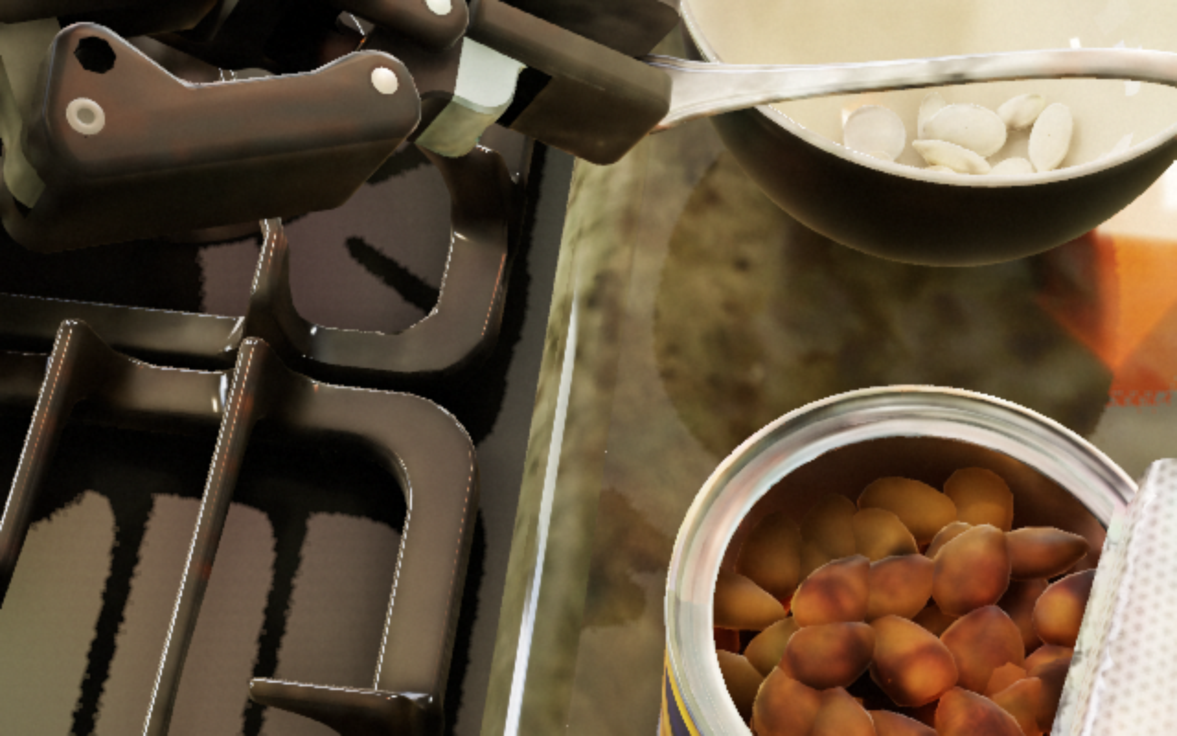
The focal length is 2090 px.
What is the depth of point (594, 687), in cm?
39.1
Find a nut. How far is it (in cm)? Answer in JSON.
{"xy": [975, 661], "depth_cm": 33.8}
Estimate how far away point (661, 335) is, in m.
0.433
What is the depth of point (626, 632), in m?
0.397
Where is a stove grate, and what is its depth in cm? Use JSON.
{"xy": [239, 413], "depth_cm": 55.3}
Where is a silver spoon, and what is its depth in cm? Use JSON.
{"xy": [699, 94], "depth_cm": 35.6}
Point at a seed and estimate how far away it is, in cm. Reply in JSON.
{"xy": [951, 127], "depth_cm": 44.3}
